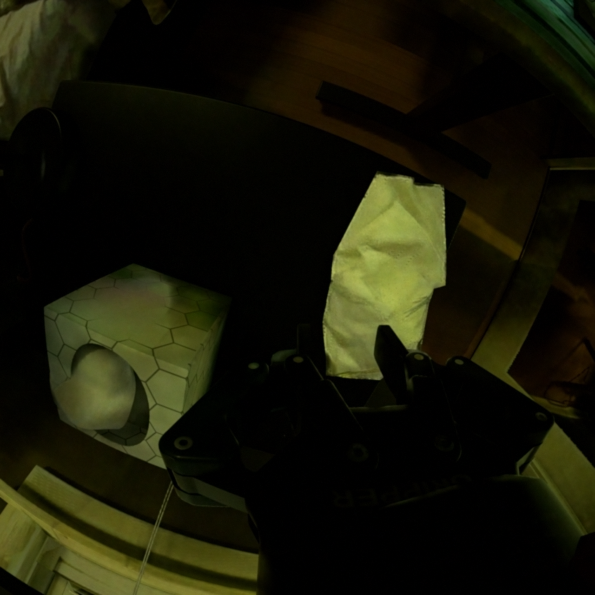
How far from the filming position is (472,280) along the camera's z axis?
94.7cm

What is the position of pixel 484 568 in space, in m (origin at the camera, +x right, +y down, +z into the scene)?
(0.024, 0.035, 0.021)

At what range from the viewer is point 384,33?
2.182ft

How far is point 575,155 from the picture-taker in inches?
23.09

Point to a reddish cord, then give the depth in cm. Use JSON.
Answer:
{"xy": [30, 271], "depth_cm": 25.7}

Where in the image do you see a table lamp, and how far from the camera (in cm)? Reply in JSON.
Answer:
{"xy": [51, 136], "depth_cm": 18.8}

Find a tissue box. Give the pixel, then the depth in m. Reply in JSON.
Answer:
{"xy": [151, 366], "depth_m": 0.151}

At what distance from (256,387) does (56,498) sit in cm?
37.8

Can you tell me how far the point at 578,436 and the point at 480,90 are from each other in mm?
847

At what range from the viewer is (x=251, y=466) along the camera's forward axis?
1.417ft

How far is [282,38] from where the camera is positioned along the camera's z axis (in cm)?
68.4

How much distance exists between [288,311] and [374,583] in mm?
254

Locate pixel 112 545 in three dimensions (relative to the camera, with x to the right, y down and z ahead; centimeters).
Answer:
(-21.8, 29.2, 20.6)

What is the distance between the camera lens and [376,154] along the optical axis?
9.02 inches

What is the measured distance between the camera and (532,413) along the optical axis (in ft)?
0.254

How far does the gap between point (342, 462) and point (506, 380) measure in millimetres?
1067

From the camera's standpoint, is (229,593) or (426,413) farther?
(229,593)

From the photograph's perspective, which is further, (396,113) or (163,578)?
(396,113)

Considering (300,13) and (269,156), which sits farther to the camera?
(300,13)

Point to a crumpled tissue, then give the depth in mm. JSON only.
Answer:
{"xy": [400, 238], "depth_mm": 240}

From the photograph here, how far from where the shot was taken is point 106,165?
0.750 ft
